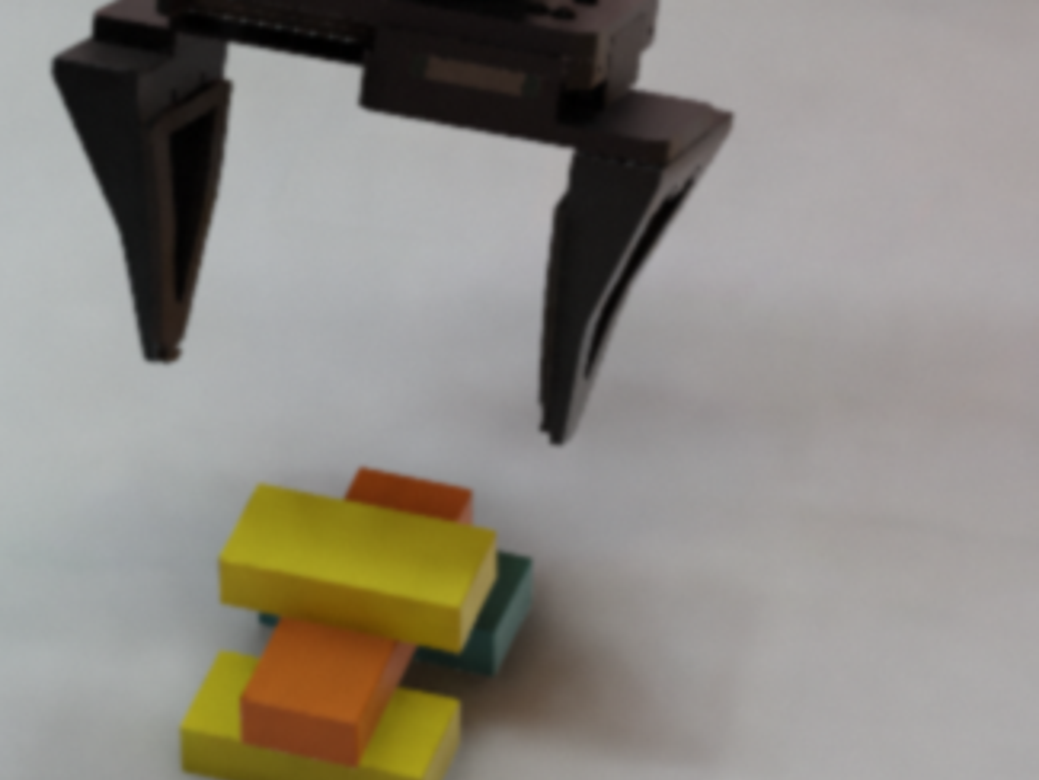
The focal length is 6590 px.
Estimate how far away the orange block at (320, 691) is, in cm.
151.7
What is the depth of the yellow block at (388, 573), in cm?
153.6
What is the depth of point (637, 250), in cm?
149.7
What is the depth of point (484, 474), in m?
1.624
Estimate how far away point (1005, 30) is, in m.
1.763
